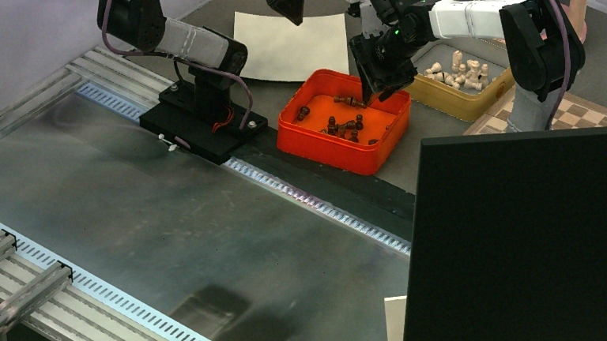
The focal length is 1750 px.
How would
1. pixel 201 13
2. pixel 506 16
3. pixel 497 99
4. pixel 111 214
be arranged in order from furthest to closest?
pixel 201 13 → pixel 497 99 → pixel 111 214 → pixel 506 16

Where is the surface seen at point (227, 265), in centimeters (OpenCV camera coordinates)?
(-12.0, 15.0, 276.3)

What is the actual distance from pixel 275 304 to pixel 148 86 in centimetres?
61.6

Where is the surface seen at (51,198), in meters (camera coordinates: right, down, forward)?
(-0.414, 0.046, 2.884)

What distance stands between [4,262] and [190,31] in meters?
0.48

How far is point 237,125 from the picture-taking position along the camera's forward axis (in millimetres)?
3008

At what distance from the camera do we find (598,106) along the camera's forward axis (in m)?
3.08

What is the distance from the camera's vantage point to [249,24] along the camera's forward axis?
10.752ft

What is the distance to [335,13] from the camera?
3350 millimetres

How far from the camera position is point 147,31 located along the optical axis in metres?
2.74

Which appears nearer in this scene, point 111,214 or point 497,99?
point 111,214

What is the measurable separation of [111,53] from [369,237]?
68.4 cm

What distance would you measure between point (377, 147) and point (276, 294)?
0.35 metres

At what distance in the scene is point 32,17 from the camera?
3048 mm

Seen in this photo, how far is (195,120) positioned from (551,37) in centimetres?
74.6

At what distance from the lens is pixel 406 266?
2774 millimetres

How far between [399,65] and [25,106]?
696mm

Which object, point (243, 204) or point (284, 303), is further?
point (243, 204)

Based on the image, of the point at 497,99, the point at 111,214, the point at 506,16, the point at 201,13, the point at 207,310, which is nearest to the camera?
the point at 506,16

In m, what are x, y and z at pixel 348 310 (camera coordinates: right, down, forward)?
(0.069, 0.215, 2.688)

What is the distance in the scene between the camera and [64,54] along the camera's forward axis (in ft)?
10.38

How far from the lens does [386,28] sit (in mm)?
2871
